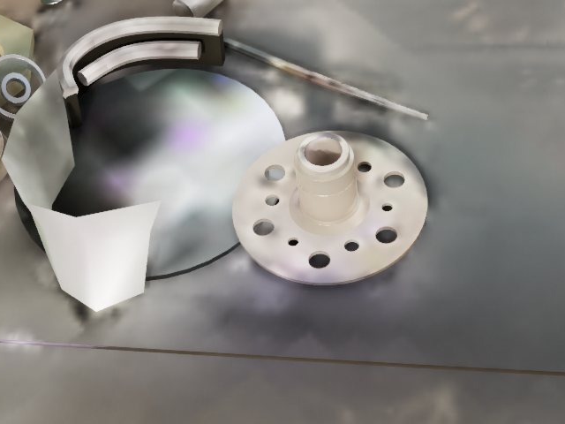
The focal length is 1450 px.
The thin rod seen at (x=298, y=72) closer than 100 centimetres to the lens?
=> yes
Would you say the round metal ring seen at (x=25, y=60) sits under 62 centimetres away from the camera?
=> no
The perforated metal disc seen at (x=320, y=215): more than 110 centimetres from the lens or not?
=> no
Along the viewing direction, how far away is the curved metal shoe seen at (x=149, y=35)?
=> 82.3 centimetres
Estimate the camera's range to the point at (x=445, y=197).
=> 74.9 centimetres
whether the point at (x=215, y=409) is farther from the viewer than the point at (x=434, y=77)
=> no
